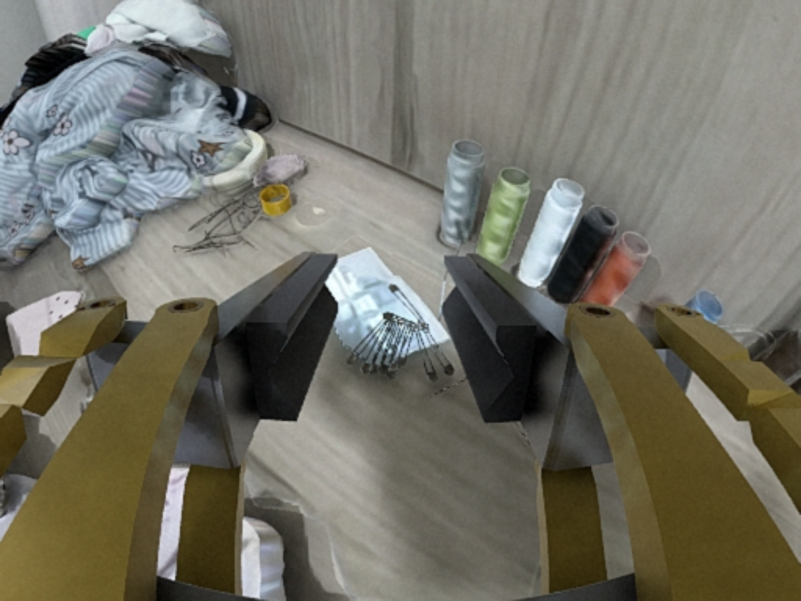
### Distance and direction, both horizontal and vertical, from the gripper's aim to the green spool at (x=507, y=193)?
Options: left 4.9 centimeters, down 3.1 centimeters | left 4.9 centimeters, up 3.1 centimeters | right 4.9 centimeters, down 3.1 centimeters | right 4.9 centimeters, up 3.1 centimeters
right 4.9 centimeters, up 3.1 centimeters

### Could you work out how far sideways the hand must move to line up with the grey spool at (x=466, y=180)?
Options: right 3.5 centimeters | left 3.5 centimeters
right 3.5 centimeters

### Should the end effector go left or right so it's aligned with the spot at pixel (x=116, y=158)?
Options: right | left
left

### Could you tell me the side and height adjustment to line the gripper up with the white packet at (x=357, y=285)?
left 1.6 centimeters, down 1.4 centimeters

